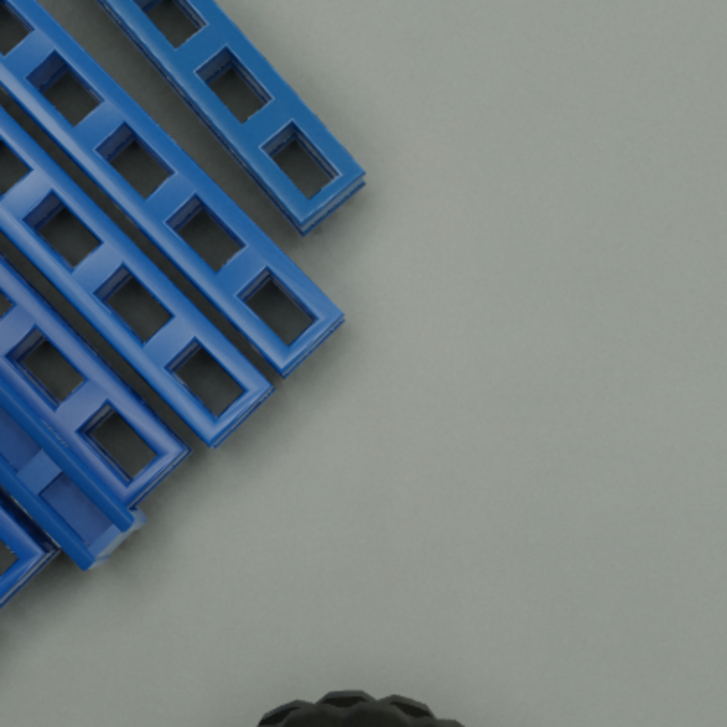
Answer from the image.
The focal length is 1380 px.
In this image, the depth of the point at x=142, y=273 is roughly 15.4 centimeters.
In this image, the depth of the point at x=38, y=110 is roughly 15.5 centimeters.
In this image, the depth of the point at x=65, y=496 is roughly 15.2 centimeters.
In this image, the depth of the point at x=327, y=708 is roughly 10.4 centimeters.
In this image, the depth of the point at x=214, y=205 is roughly 15.5 centimeters.
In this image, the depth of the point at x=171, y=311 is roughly 15.4 centimeters.
